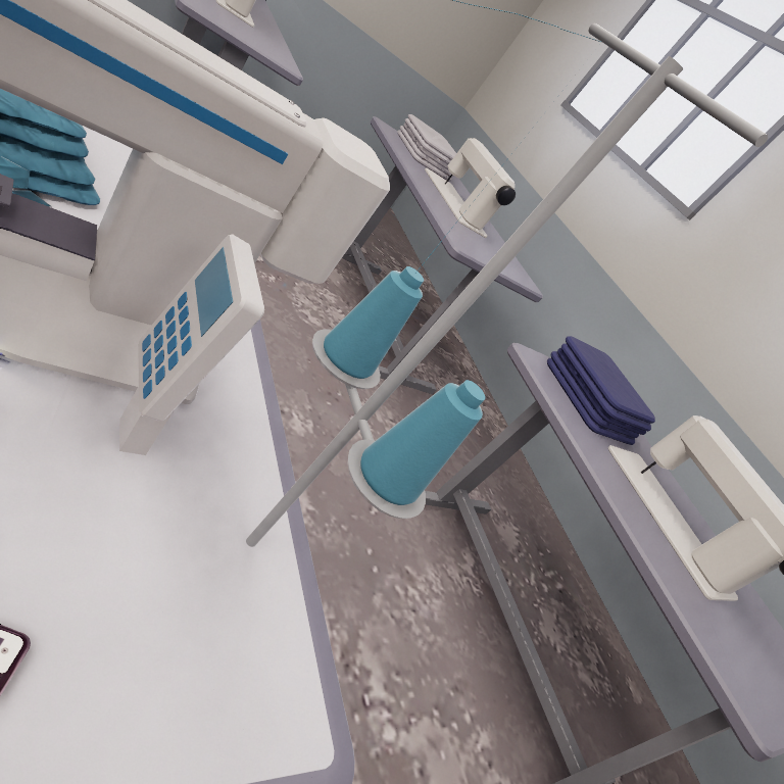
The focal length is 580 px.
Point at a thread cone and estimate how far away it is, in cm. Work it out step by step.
Pixel: (376, 335)
Edges: (337, 367), (423, 281)
Span in pixels = sqrt((423 - 337)^2 + (367 - 281)^2) = 122 px
Real span: about 12.5 cm
Distance = focal length * real span / span in pixels = 580 * 12.5 / 122 = 59.4 cm
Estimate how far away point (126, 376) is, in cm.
73.7
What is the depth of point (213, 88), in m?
0.57
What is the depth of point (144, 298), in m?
0.71
